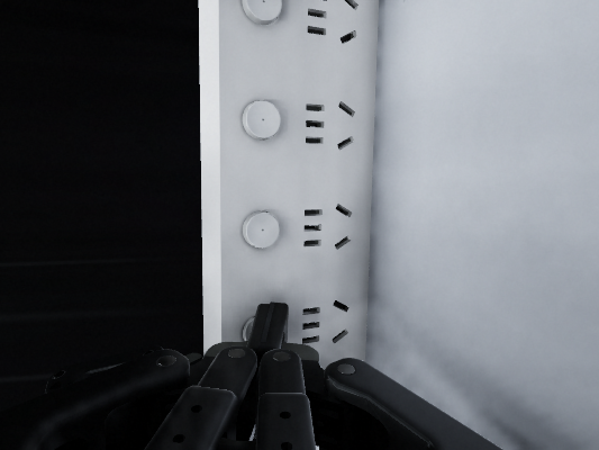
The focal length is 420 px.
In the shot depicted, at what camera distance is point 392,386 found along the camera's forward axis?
106mm

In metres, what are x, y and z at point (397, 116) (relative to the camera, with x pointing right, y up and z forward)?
(0.038, 0.042, 0.162)

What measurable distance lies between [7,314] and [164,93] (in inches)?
29.22

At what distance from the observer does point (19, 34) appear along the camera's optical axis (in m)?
1.026

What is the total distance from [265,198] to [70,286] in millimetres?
1194

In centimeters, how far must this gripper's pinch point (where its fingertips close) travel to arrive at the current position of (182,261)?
111.6

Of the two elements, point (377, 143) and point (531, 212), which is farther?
point (377, 143)

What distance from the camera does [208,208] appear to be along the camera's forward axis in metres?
0.171

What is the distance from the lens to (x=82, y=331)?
1.250 metres

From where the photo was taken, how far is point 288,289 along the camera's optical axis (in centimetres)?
17.1

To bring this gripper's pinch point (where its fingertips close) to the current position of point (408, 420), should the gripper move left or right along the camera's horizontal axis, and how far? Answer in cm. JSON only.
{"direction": "right", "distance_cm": 3.5}

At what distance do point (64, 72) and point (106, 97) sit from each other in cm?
12.2

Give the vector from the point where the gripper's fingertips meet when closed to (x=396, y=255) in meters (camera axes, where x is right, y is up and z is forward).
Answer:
(0.049, 0.028, -0.001)

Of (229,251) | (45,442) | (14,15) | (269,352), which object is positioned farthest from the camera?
(14,15)

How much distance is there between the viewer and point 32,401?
0.096m

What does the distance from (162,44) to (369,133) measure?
1.126 meters

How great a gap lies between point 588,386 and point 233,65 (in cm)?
14.2

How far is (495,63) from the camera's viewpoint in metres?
0.115

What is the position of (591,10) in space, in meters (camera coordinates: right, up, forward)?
(0.063, 0.046, 0.090)

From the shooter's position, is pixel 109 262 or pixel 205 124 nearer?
pixel 205 124

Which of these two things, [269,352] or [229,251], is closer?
[269,352]

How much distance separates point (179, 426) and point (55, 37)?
48.86 inches

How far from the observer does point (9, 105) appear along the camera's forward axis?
1050mm

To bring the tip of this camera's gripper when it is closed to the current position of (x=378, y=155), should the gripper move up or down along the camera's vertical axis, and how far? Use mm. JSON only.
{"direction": "up", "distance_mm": 70}

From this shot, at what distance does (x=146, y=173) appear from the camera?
1158mm

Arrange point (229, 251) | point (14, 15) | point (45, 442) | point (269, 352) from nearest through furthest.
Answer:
point (45, 442)
point (269, 352)
point (229, 251)
point (14, 15)

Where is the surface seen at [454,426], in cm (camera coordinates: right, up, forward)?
(3.5, -4.5, 9.3)
